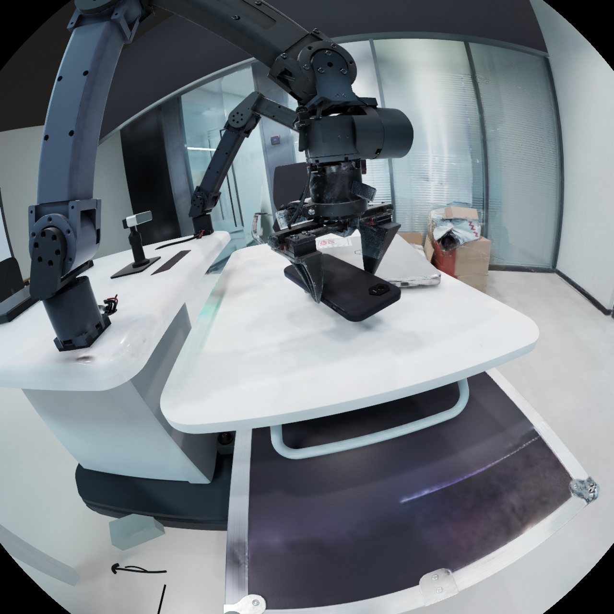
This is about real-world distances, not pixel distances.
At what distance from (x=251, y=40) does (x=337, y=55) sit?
83 millimetres

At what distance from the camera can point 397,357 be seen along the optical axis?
261 mm

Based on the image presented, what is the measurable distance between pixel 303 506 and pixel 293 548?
0.204 feet

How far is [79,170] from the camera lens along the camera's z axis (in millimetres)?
153

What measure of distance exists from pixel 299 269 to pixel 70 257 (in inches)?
9.44

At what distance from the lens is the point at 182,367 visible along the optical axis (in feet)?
0.96

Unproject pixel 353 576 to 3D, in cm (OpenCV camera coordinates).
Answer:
(5.2, 30.1, 18.5)

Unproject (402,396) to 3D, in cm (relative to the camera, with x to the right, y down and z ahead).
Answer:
(8.9, 8.3, 22.7)

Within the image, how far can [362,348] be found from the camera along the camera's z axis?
285 millimetres

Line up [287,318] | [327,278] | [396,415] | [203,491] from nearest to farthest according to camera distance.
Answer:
1. [327,278]
2. [287,318]
3. [396,415]
4. [203,491]

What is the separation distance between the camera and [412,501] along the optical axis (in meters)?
0.26

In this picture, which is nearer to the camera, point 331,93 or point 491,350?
point 331,93

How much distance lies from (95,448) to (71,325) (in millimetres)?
675

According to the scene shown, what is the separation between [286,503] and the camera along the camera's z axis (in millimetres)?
288

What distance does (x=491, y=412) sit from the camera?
13.94 inches

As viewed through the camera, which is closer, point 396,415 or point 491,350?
point 491,350

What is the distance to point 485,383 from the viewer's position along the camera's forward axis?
0.42 m

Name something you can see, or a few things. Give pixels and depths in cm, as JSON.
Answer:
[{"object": "black phone", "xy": [339, 285], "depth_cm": 32.3}]
